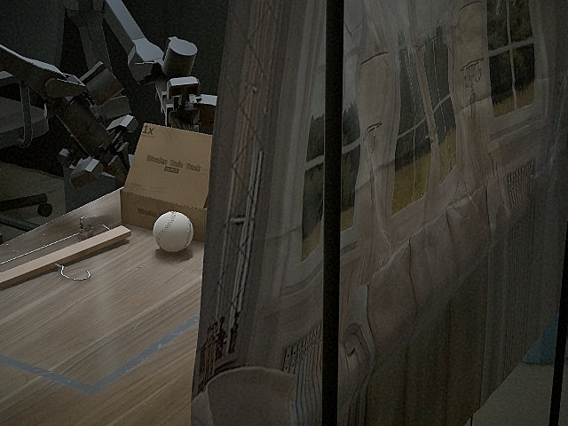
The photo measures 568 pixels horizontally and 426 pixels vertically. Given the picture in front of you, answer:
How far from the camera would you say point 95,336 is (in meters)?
1.837

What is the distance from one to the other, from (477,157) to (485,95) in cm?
12.2

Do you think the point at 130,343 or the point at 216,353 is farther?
the point at 130,343

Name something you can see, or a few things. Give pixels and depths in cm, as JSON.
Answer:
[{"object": "white ball", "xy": [169, 224], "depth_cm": 210.3}, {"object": "wooden trouser hanger", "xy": [98, 242], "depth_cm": 213.3}]

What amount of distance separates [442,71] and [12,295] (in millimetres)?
832

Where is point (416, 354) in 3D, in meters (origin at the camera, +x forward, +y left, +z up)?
(2.037, -0.231, -0.246)

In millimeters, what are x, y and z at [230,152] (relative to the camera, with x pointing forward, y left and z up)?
(1322, 61, 69)

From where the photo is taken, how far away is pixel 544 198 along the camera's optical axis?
99.70 inches

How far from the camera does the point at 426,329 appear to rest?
205.9 cm

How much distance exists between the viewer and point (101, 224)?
2264 mm

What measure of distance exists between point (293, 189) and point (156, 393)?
0.424 metres

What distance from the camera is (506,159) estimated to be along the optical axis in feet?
7.598

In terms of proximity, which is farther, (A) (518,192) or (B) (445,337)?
(A) (518,192)

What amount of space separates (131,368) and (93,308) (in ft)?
0.709

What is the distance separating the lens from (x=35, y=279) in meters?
2.030

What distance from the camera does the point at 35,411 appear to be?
5.353 feet

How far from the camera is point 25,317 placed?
1896 mm

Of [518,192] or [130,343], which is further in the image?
[518,192]
